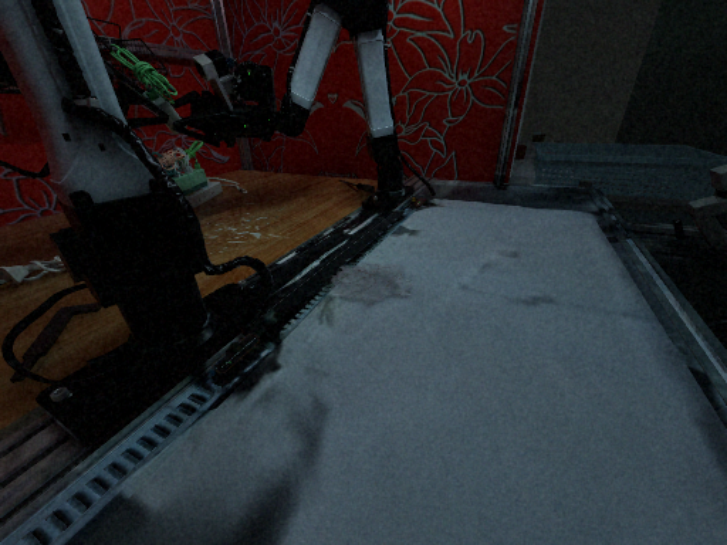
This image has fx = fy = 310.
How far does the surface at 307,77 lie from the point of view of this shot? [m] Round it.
0.62 m.
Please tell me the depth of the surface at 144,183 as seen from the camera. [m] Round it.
0.25 m.
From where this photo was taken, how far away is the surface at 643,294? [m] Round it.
0.39 m.
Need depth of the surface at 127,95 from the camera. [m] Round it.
0.43 m.
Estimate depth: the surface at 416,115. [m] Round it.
0.97 m.
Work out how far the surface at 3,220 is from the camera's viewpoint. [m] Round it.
0.73 m.
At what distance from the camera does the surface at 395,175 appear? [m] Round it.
0.74 m.
